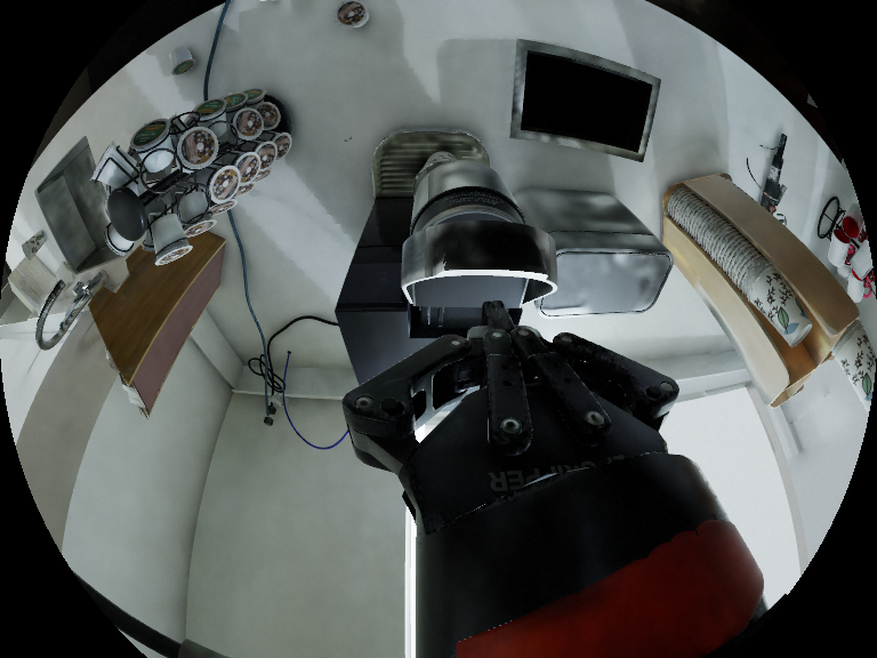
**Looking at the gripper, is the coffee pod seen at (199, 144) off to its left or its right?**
left

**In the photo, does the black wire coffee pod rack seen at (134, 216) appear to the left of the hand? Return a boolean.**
true

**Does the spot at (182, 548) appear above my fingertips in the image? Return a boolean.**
false

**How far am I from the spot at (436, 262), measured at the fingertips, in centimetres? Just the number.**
4.5

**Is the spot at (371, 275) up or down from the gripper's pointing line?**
down

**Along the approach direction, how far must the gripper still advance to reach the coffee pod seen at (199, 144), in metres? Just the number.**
0.127

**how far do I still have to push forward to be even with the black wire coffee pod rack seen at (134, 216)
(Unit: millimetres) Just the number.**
61

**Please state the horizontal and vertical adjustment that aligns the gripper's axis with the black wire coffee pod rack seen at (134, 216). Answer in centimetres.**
left: 33.5 / up: 9.0

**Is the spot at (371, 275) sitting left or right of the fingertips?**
left

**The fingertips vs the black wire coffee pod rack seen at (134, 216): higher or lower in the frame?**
lower

